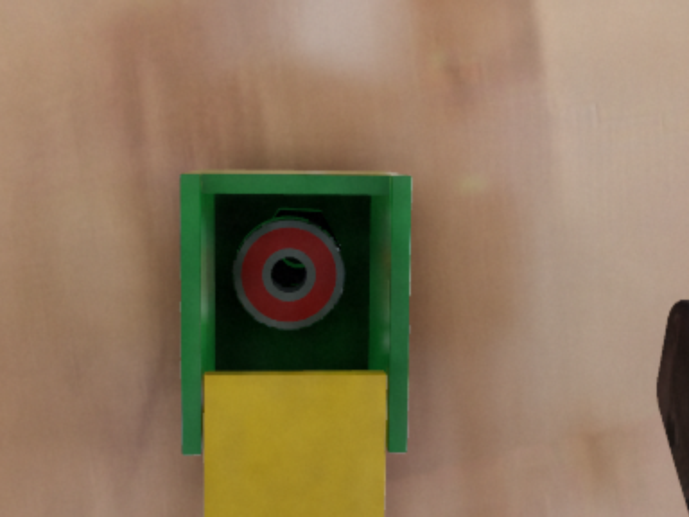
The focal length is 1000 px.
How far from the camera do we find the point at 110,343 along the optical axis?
0.604 feet

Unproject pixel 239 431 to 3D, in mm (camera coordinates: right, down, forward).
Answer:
(-16, 26, 150)

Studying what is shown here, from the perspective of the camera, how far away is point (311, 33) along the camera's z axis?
181 mm

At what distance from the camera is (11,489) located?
186mm

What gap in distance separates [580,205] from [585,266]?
12mm

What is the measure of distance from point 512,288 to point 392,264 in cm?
4.6

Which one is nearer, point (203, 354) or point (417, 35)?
point (203, 354)

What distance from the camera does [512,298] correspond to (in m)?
0.188

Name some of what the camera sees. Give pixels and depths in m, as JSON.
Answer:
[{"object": "bearing", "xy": [322, 284], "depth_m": 0.169}]

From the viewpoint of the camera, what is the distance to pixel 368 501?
0.502 ft

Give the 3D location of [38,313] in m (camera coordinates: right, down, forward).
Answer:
(-0.056, 0.010, 0.183)

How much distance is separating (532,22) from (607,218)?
39 mm

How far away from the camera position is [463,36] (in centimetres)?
18.3

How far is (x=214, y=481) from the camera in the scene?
0.151 metres

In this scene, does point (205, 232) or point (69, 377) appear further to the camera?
point (69, 377)

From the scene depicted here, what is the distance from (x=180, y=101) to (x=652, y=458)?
0.112 m

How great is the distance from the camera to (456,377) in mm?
189
